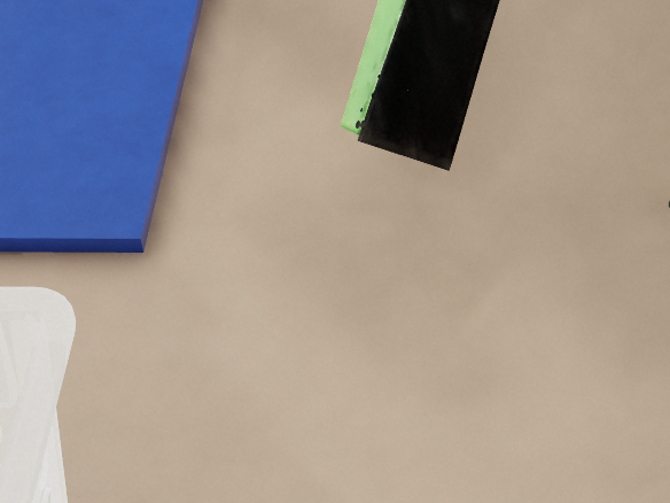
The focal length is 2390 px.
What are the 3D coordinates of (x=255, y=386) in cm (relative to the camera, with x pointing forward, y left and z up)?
(46.7, 1.6, -2.6)

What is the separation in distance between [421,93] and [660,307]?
7.1 cm

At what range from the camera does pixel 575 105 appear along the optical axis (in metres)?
0.520

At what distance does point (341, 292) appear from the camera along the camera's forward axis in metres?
0.484

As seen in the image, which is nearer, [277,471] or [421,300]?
[277,471]

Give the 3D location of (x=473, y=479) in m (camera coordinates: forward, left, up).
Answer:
(0.445, -0.026, -0.042)

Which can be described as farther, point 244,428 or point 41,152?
point 41,152

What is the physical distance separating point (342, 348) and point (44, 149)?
0.090 m

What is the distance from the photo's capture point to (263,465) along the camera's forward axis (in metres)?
0.452

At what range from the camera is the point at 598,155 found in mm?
507

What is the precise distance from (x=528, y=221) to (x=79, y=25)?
0.401ft

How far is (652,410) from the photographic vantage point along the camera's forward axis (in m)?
0.453

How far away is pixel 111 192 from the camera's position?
19.95 inches

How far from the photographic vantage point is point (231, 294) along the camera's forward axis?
0.487 metres

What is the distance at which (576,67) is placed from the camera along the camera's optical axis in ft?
1.737

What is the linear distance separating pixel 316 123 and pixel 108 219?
5.4cm

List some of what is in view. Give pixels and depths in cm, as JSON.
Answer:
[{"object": "blue square panel", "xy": [31, 91], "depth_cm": 53.5}]

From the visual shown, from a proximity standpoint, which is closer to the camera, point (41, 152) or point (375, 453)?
point (375, 453)
